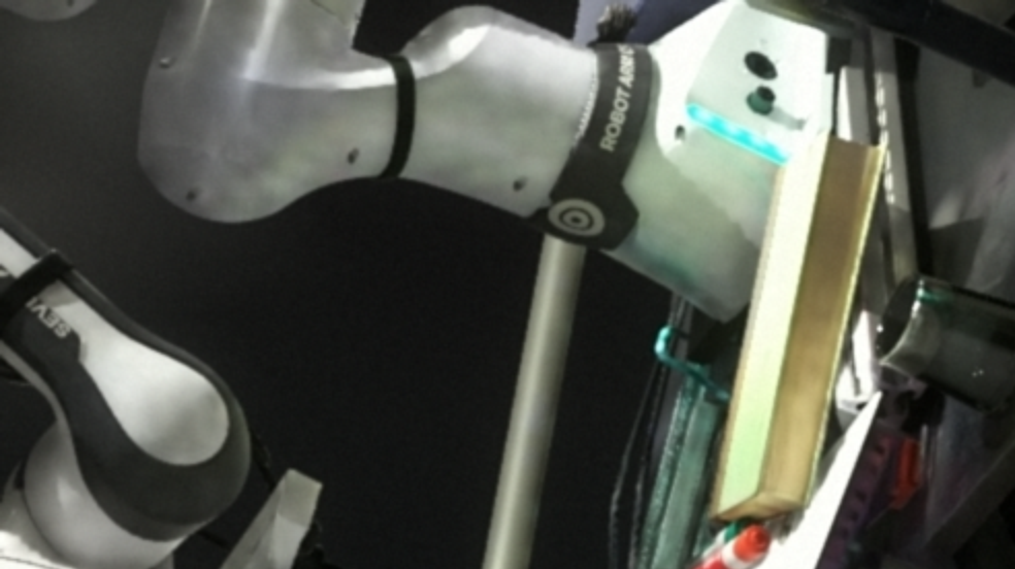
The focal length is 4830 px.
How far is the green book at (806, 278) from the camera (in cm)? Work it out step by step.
True size ≈ 22.5 cm
Edges: (755, 518), (837, 136)
Size in the image = √((837 - 755)² + (518 - 136)²) = 391 px
Depth = focal length · true size / size in the image = 4830 · 22.5 / 391 = 277.9 cm
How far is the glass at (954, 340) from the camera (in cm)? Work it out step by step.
True size ≈ 5.7 cm
Edges: (938, 390), (971, 290)
Size in the image = √((971 - 938)² + (390 - 290)²) = 105 px
Depth = focal length · true size / size in the image = 4830 · 5.7 / 105 = 262.2 cm
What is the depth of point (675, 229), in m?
2.91
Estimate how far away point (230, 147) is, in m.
2.81
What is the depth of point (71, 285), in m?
2.63
